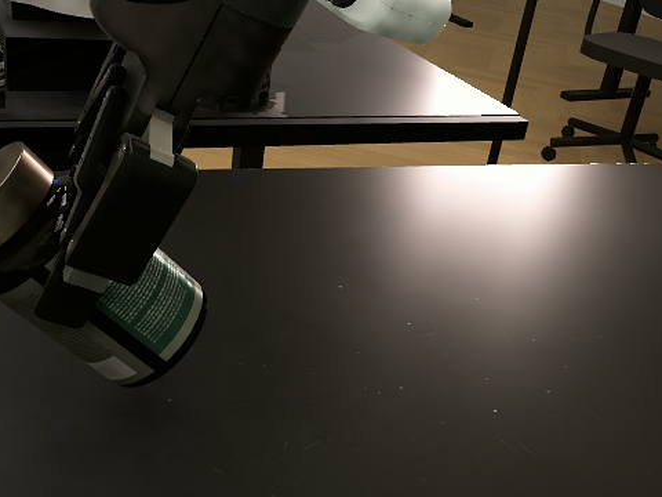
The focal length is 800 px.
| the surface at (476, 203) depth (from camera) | 73.1 cm |
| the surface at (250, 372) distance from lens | 46.5 cm |
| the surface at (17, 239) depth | 34.1 cm |
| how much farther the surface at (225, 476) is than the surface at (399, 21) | 12.0 cm |
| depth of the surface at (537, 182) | 80.0 cm |
